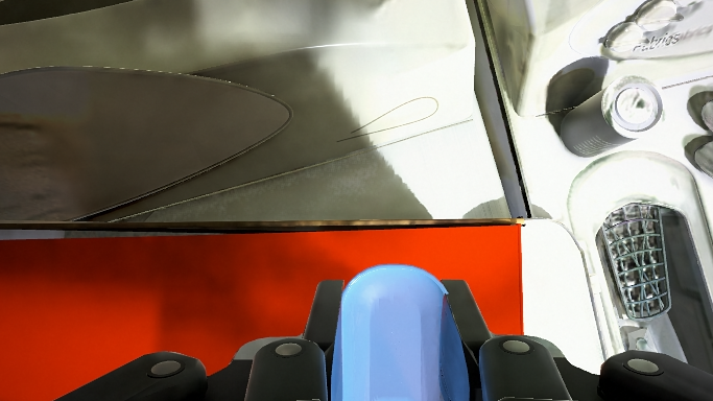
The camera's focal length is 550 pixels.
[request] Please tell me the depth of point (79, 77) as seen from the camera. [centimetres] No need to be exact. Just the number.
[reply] 34
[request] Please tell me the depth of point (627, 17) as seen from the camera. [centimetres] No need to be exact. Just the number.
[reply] 37
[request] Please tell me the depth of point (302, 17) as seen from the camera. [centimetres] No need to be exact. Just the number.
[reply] 36
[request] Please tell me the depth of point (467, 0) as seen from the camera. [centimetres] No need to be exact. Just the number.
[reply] 50
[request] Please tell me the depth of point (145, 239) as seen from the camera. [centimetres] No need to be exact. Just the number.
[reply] 19
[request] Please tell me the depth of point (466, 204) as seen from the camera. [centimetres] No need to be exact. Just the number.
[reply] 46
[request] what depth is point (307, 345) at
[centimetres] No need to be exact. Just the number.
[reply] 9
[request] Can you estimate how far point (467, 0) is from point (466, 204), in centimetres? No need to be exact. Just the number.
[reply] 19
